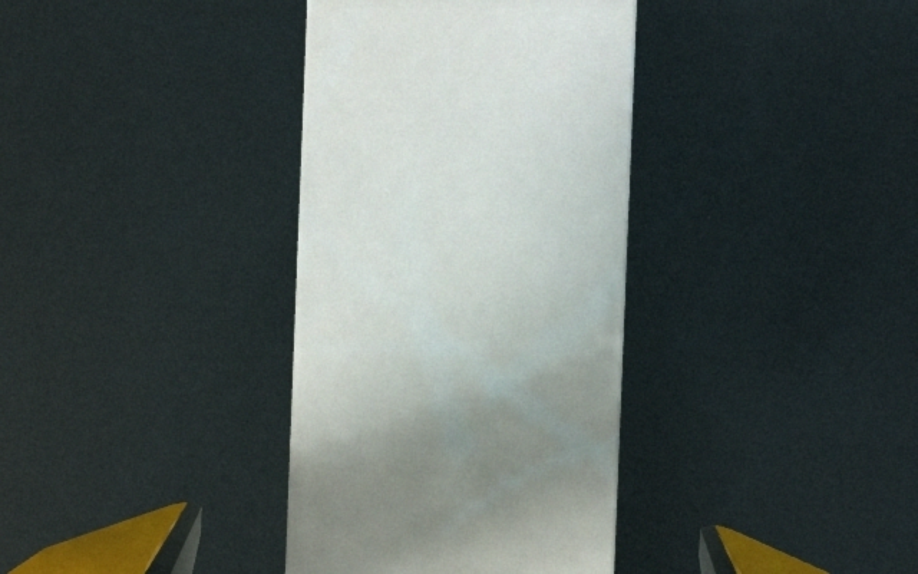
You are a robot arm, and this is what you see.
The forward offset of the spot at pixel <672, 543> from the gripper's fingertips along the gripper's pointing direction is 7.9 cm.
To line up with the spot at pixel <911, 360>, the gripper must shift right.
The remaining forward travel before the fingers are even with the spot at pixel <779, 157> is 7.9 cm.
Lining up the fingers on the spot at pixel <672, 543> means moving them 9.1 cm to the right and 4.9 cm down.
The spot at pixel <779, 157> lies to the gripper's right.
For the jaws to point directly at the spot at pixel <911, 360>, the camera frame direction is up.
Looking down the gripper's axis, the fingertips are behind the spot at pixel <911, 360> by 7.9 cm.
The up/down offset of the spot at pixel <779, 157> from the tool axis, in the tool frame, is 11.2 cm up.
